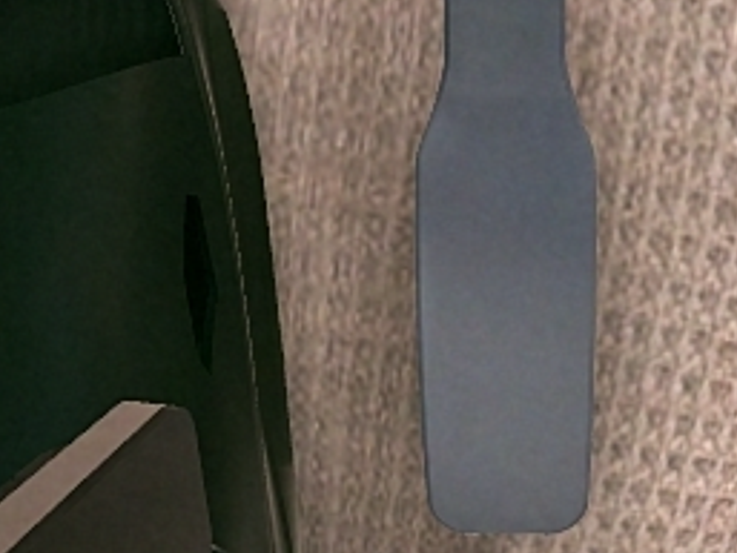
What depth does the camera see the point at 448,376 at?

around 17.7 cm

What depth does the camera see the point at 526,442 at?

around 17.8 cm

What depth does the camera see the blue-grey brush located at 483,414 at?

around 17.8 cm

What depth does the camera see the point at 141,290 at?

around 17.0 cm

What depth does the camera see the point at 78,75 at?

around 20.4 cm

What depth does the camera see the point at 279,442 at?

around 21.7 cm

